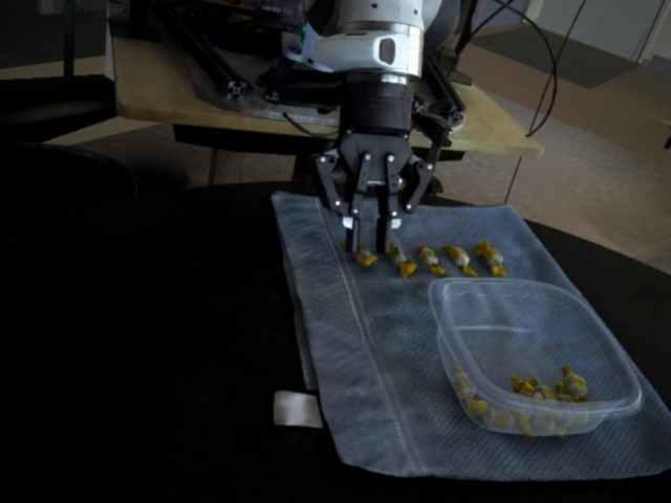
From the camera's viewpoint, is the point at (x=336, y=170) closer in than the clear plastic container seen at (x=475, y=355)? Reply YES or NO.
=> NO
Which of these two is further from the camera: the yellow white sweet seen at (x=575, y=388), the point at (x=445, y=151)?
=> point at (x=445, y=151)
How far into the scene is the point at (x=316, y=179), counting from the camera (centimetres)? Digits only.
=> 70
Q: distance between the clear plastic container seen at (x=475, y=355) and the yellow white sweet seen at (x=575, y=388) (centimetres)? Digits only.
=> 9
